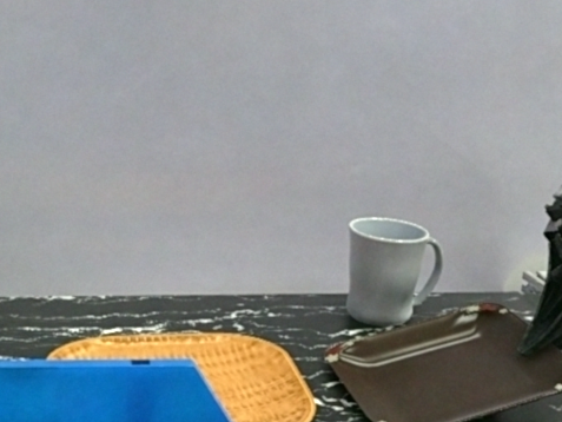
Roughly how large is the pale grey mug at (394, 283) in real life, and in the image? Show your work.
Actual size: about 11.8 cm
Endpoints: (393, 326), (396, 219)
Size in pixels = sqrt((396 - 393)^2 + (326 - 219)^2) = 107 px
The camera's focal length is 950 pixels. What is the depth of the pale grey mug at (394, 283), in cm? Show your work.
Depth = focal length * actual size / size in pixels = 950 * 11.8 / 107 = 104.8 cm
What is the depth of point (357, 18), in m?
1.055
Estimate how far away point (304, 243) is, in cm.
113.2
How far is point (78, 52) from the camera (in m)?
0.960
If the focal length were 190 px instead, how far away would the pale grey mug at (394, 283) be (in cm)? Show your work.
Depth = focal length * actual size / size in pixels = 190 * 11.8 / 107 = 21.0 cm
